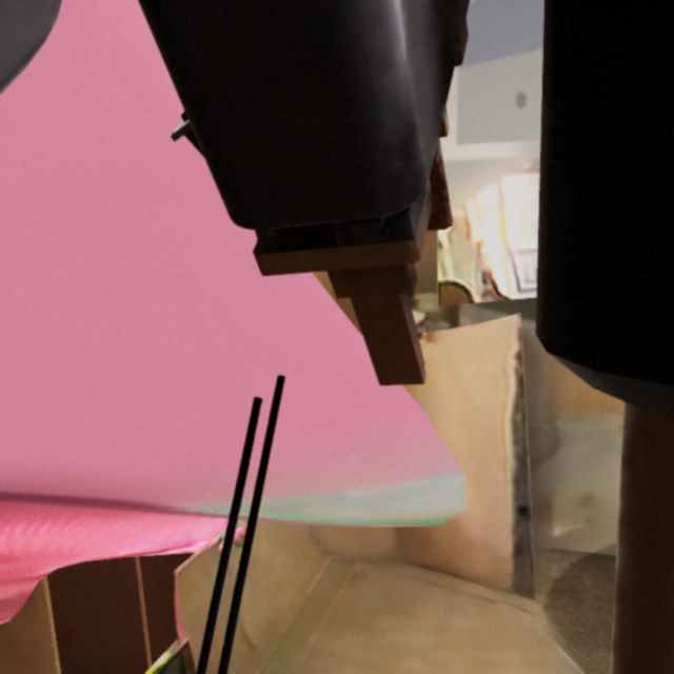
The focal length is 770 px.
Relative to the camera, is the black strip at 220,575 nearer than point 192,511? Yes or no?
Yes.
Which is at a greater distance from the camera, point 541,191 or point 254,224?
Point 541,191.
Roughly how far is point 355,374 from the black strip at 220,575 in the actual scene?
239 mm.
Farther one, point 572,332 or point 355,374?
Point 355,374.
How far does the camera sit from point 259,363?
582 mm.
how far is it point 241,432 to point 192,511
103 mm.
